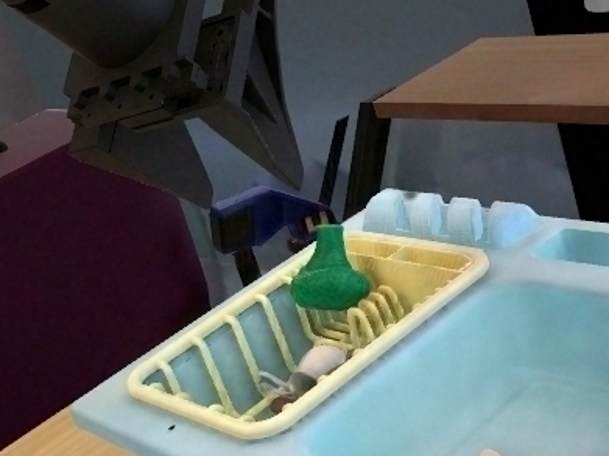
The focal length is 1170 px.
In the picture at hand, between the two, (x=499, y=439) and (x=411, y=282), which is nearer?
(x=499, y=439)

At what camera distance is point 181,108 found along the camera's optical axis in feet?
1.72

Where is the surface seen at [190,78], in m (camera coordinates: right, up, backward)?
(-0.049, 0.065, -0.507)

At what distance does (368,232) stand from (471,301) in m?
0.12

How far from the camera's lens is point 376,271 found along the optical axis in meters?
0.70

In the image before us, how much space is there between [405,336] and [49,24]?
240 millimetres

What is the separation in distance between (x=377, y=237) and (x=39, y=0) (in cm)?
28.7

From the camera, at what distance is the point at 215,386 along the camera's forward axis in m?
0.69

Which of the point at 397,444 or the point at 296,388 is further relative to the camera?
the point at 296,388

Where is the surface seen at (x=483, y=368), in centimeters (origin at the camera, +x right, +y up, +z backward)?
(9.6, -7.5, -62.7)

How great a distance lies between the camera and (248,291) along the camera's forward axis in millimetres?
703

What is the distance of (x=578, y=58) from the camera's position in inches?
37.51

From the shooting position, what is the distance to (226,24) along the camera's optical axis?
52.9 centimetres

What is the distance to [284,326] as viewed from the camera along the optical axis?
715mm

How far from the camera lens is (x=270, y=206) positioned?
0.94 m

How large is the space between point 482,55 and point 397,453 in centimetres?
54.3

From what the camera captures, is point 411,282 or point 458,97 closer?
point 411,282
